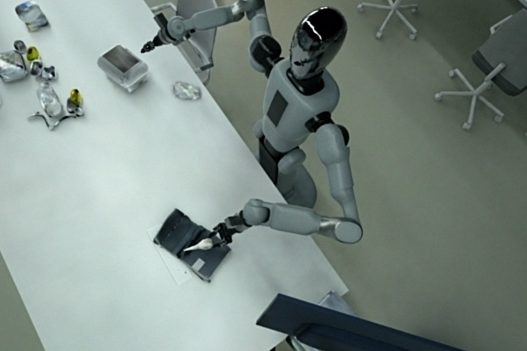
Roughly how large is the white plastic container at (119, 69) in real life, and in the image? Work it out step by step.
Physical span ≈ 20.3 cm
Edge pixels: (105, 51), (138, 78)
Apparent span = √((138 − 105)² + (78 − 51)²) = 43 px
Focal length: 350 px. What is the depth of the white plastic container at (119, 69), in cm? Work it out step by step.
Depth = focal length × physical span / apparent span = 350 × 20.3 / 43 = 165.2 cm
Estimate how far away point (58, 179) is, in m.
1.623
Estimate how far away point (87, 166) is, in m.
1.664
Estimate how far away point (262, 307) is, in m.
1.540
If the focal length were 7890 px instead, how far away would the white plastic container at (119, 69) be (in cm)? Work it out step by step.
Depth = focal length × physical span / apparent span = 7890 × 20.3 / 43 = 3724.8 cm
